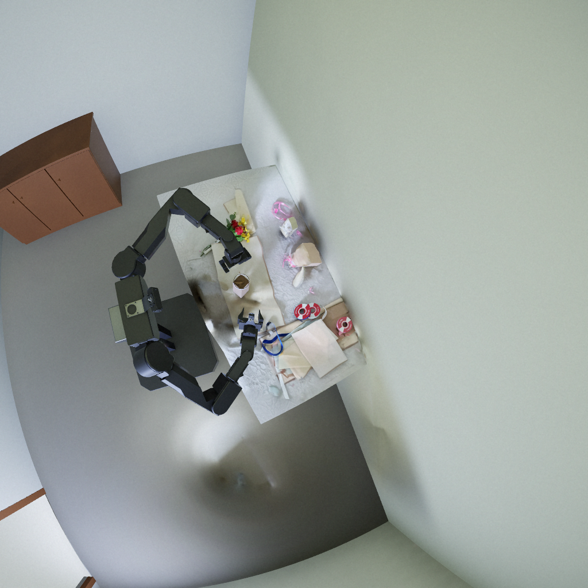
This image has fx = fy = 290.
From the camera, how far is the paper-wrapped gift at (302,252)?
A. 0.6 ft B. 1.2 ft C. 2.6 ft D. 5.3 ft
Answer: D
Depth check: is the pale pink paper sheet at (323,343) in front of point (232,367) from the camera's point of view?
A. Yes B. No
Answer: B
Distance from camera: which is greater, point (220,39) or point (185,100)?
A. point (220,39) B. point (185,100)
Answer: B
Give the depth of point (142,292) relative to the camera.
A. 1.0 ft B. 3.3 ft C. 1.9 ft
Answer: B
